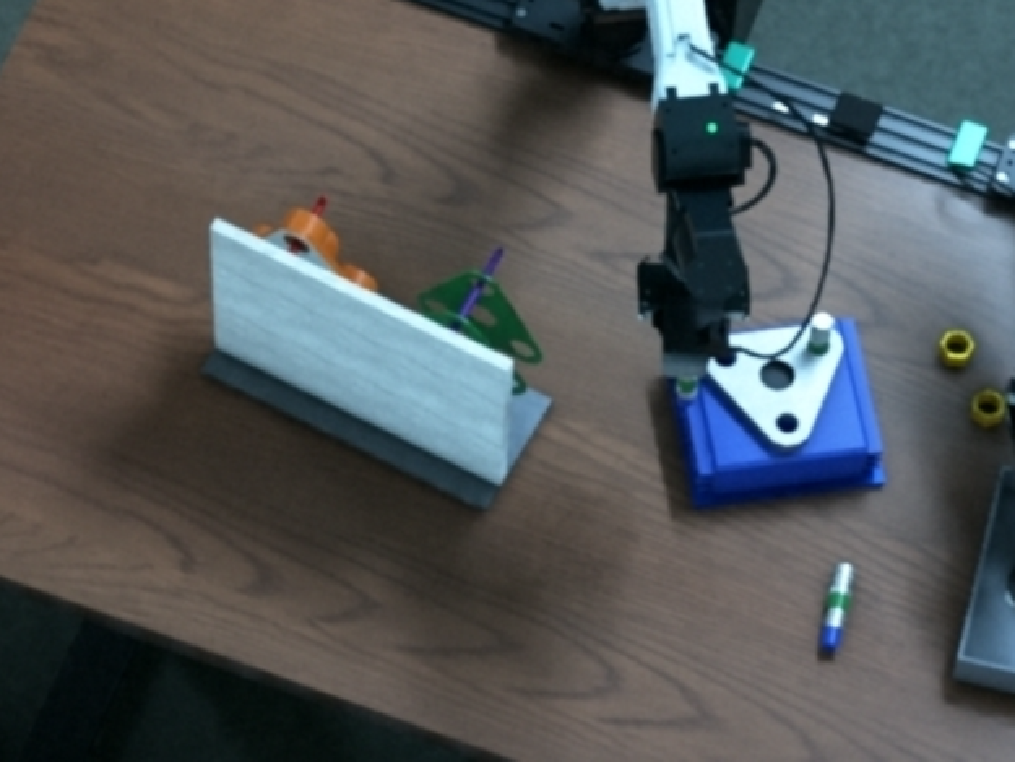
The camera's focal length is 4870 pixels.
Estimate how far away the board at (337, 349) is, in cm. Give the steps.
Physical size ≈ 33.8 cm
Opposite edges: (212, 287), (527, 444)
Size in pixels = √((527 - 212)² + (444 - 287)²) = 352 px
Distance from the camera = focal length × physical size / size in pixels = 4870 × 33.8 / 352 = 467.6 cm
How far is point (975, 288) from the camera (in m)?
4.75
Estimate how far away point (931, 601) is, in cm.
458.0
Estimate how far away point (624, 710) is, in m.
4.51
